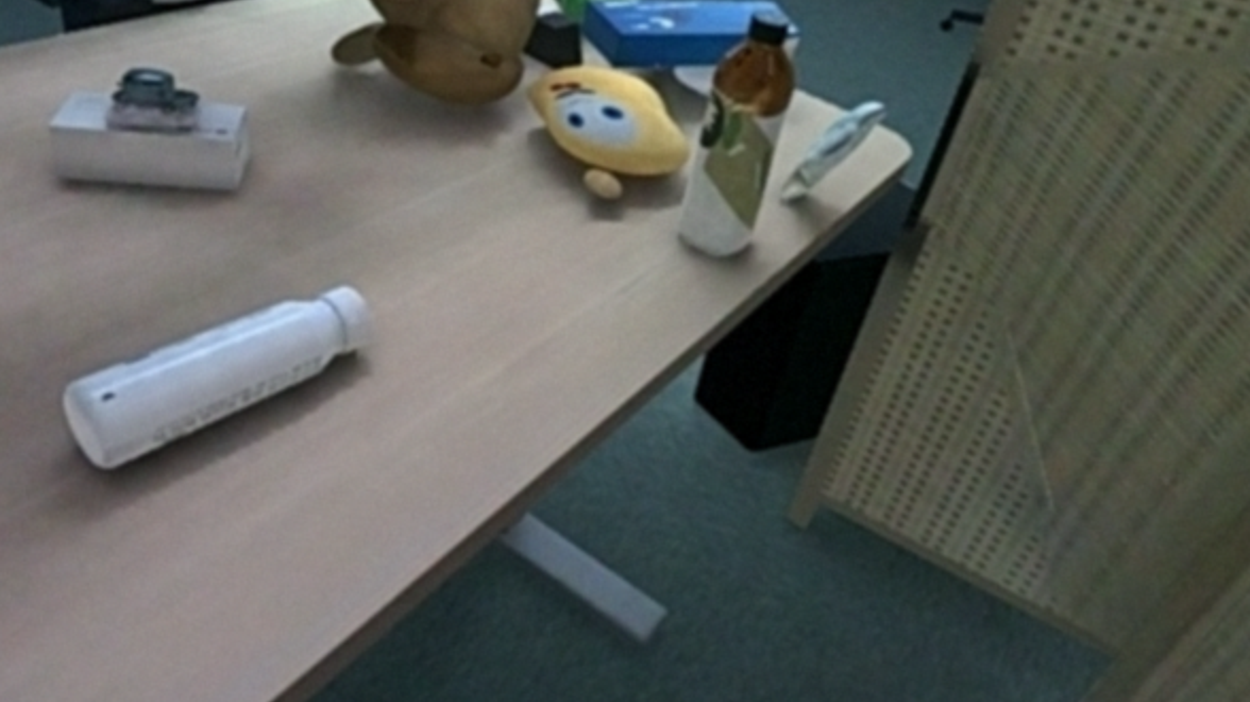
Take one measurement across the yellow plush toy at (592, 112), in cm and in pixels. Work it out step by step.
Real size ≈ 16.3 cm
Opposite edges: (527, 91), (688, 145)
Apparent size = sqrt((688 - 527)^2 + (145 - 91)^2) = 170 px
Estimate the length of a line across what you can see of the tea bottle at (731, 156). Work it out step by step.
Real size ≈ 17.8 cm
Opposite edges: (705, 250), (764, 44)
Apparent size = sqrt((764 - 705)^2 + (250 - 44)^2) = 214 px
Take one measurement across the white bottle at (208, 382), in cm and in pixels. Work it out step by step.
Real size ≈ 4.8 cm
Opposite edges: (191, 338), (222, 416)
Apparent size = sqrt((222 - 191)^2 + (416 - 338)^2) = 84 px
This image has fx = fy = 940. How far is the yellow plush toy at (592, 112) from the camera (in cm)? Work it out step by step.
Depth = focal length * real size / apparent size = 940 * 16.3 / 170 = 90.1 cm
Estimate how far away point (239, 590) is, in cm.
46.8
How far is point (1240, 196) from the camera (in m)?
0.984
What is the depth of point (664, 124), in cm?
85.1
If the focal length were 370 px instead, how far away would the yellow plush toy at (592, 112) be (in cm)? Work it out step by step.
Depth = focal length * real size / apparent size = 370 * 16.3 / 170 = 35.5 cm
